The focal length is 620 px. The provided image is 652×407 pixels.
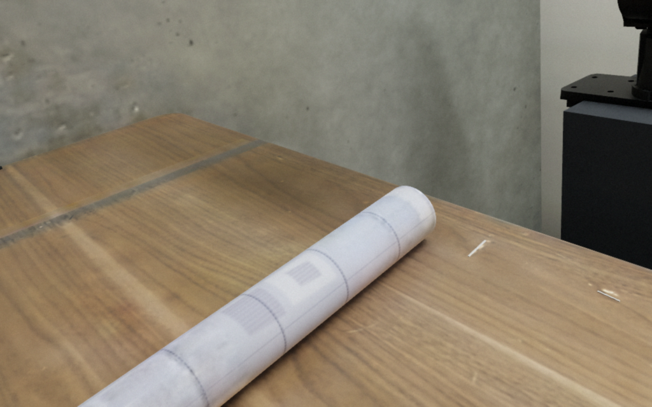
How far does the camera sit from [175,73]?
2.672ft

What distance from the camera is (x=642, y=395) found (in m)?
0.270

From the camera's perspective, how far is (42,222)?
54.4cm

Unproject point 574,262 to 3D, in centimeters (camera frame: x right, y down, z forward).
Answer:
(14.8, 3.5, 36.9)

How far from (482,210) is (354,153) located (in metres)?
0.393

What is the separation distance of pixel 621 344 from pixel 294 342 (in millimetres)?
161

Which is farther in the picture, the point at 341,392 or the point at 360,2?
the point at 360,2

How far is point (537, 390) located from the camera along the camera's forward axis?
0.923 ft

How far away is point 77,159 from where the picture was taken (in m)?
0.691

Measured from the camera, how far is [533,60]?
1.272m

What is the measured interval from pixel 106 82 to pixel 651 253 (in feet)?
2.099

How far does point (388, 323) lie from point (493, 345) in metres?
0.059

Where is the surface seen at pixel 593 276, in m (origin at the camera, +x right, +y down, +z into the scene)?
(0.153, 0.042, 0.353)

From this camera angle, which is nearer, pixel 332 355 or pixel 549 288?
pixel 332 355

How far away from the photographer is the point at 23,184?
0.642m

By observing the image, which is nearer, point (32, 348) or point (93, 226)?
point (32, 348)

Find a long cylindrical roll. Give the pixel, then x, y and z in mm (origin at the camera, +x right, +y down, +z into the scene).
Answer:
(277, 307), at (-24, 53, 312)

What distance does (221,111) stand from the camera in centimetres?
86.9
